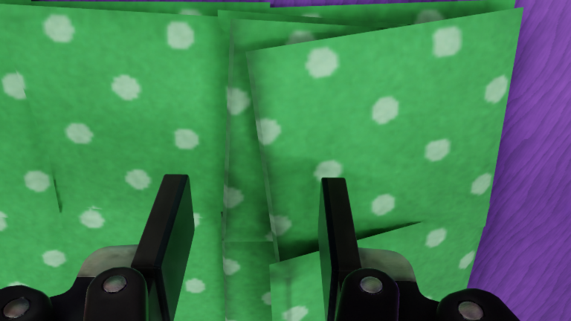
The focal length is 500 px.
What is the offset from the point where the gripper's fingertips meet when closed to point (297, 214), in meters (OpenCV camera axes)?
(0.013, 0.005, 0.013)

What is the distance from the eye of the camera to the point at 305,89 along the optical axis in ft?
0.46

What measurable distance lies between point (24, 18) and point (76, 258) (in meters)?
0.10

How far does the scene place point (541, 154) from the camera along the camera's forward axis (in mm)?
182

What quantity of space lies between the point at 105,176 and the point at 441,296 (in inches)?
5.45

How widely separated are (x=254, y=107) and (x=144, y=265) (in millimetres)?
53

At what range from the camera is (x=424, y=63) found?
14.2cm

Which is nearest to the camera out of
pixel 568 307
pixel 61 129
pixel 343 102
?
pixel 343 102

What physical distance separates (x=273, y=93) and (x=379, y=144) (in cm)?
3.8

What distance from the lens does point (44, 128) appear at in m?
0.17

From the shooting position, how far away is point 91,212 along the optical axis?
0.19 m

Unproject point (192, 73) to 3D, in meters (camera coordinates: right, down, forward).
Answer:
(-0.029, -0.027, 0.157)

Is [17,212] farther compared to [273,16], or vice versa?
[17,212]

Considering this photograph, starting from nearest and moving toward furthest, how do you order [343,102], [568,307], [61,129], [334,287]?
[334,287], [343,102], [61,129], [568,307]

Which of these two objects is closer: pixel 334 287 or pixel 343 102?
pixel 334 287

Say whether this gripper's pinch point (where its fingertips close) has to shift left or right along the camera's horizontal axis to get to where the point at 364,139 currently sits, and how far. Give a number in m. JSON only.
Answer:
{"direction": "right", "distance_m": 0.033}

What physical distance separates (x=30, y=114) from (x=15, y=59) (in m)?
0.02

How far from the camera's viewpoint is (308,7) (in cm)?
15.1

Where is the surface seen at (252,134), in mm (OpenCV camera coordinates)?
(-10, -8, 154)

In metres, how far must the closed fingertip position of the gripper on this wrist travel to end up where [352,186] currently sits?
0.03

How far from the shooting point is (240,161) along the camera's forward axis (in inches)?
6.28

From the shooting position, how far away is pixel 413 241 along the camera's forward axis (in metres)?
0.18

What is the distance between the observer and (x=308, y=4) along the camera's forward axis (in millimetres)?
153

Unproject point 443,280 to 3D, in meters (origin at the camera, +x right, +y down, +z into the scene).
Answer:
(0.062, 0.047, 0.196)

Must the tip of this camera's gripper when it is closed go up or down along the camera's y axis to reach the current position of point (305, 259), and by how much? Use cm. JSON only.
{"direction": "down", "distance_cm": 2.0}

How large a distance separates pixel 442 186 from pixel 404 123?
0.102 feet

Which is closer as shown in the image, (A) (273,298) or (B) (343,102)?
(B) (343,102)
